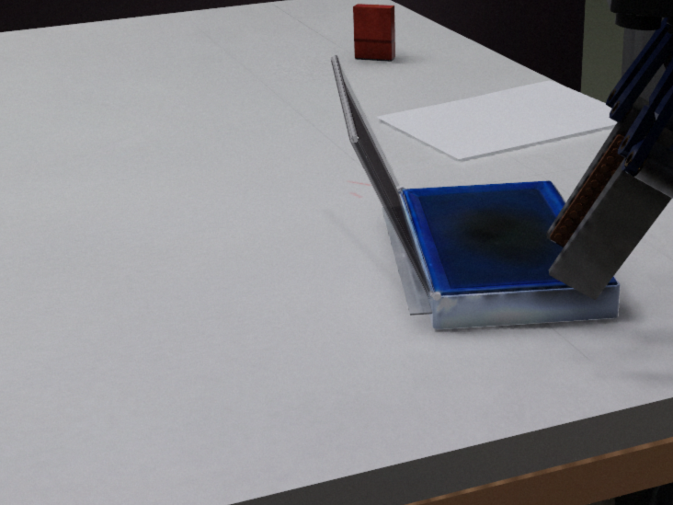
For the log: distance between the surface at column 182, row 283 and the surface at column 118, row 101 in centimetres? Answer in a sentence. A straight line from the surface at column 182, row 283 to the surface at column 118, row 101 would be 33.5 cm long.
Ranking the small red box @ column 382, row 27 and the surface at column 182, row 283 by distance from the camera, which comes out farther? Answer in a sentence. Of the small red box @ column 382, row 27 and the surface at column 182, row 283, the one sitting further away is the small red box @ column 382, row 27.
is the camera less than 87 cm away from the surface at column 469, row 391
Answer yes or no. yes
